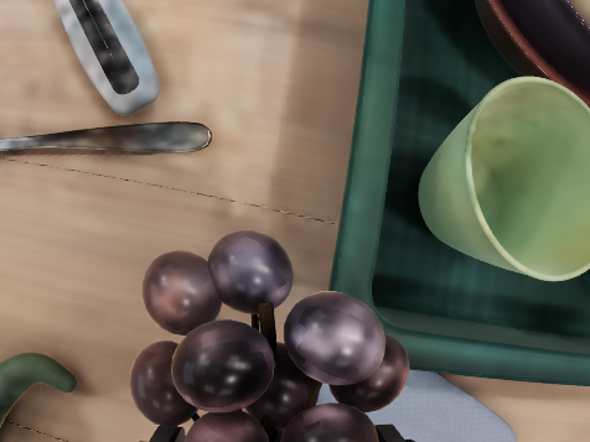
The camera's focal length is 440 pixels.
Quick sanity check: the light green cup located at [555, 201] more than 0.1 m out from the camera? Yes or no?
yes
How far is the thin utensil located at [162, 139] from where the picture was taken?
0.218 m.
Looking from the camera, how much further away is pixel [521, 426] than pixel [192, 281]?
Roughly 0.130 m.
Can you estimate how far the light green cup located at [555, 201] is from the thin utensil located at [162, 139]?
Roughly 0.198 m.
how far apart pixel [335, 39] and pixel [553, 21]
Roughly 0.117 m.
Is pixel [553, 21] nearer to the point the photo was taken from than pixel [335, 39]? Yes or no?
yes
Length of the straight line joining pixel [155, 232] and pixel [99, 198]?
About 0.036 m apart.
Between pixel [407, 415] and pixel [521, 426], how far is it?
~0.086 m
